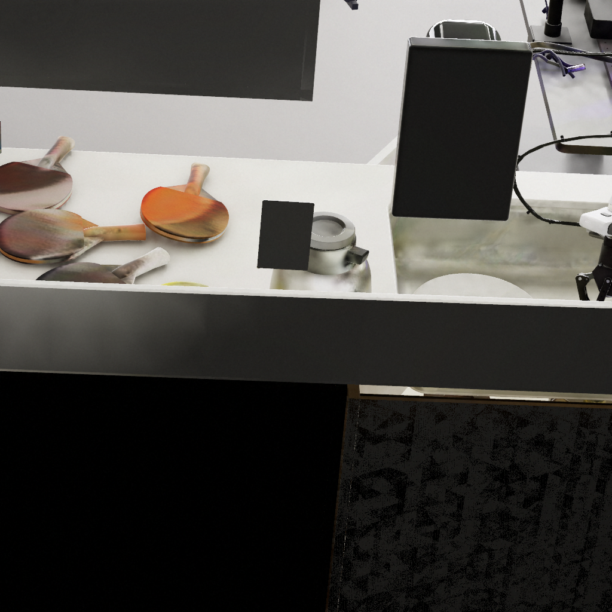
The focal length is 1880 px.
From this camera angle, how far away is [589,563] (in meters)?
3.120

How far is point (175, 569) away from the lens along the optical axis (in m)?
3.135

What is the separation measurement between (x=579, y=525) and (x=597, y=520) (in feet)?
0.109

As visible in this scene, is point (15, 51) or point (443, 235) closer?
point (15, 51)

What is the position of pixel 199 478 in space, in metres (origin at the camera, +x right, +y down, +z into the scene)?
(-0.170, 0.276, 3.021)

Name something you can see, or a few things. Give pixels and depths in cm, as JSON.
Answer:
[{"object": "orange paddle", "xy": [193, 217], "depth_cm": 317.9}]

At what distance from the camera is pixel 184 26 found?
2.530 meters

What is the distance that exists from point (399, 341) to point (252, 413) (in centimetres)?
27.5

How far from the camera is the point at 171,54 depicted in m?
2.554

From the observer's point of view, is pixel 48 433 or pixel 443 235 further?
pixel 443 235

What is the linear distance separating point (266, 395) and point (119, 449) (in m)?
0.257

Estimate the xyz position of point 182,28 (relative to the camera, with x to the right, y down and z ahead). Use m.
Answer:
(-0.166, -0.372, 2.532)

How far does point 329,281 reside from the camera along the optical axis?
286.4 cm

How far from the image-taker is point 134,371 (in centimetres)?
285.7

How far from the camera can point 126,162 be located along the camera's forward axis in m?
3.352

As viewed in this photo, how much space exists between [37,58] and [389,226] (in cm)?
87.7

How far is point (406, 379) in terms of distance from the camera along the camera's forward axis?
113.37 inches

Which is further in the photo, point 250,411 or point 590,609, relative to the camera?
point 590,609
